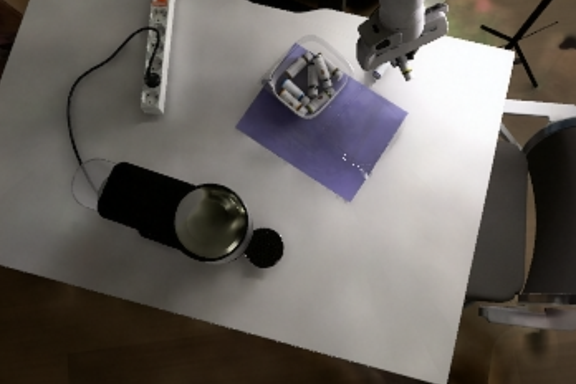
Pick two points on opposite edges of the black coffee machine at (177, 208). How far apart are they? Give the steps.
True size ≈ 28.8 cm
Edges: (107, 178), (249, 240)
Size in pixels = sqrt((249 - 107)^2 + (240 - 178)^2) = 155 px
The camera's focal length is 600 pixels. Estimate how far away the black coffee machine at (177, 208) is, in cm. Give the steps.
Depth = focal length * true size / size in pixels = 600 * 28.8 / 155 = 111.5 cm
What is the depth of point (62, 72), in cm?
146.5
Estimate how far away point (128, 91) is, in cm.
145.1
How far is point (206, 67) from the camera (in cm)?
145.8
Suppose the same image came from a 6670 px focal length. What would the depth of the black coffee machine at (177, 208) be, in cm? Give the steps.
Depth = focal length * true size / size in pixels = 6670 * 28.8 / 155 = 1239.3 cm
